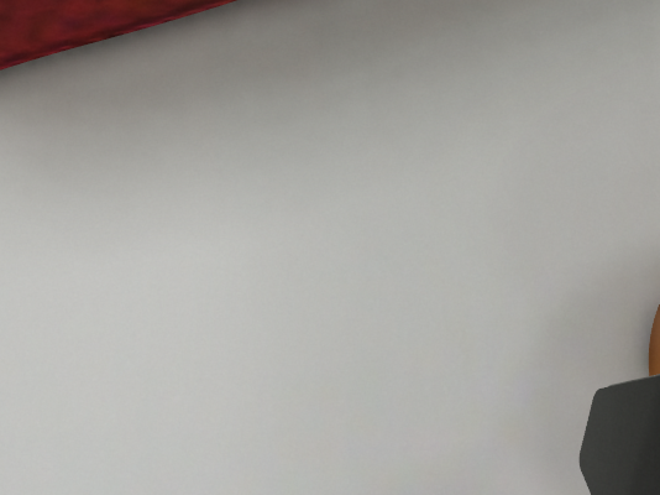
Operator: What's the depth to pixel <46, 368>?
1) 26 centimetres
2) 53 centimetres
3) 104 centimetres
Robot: 1
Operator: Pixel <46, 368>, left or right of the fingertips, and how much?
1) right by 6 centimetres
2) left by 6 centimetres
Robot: 2
